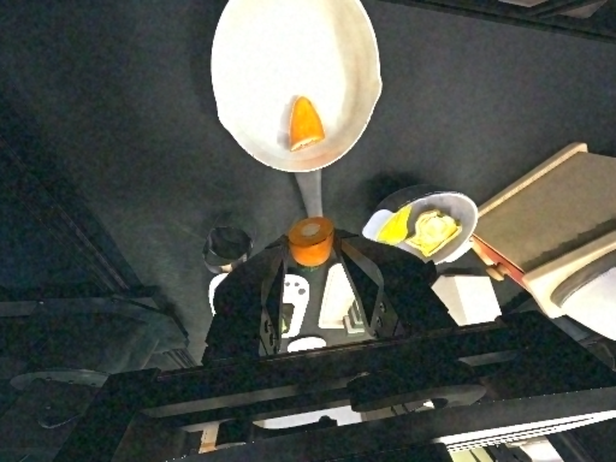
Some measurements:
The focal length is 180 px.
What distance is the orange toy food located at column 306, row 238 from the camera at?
~129 mm.
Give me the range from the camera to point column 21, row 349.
~253 mm.
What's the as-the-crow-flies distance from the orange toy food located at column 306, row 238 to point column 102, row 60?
~207 mm.
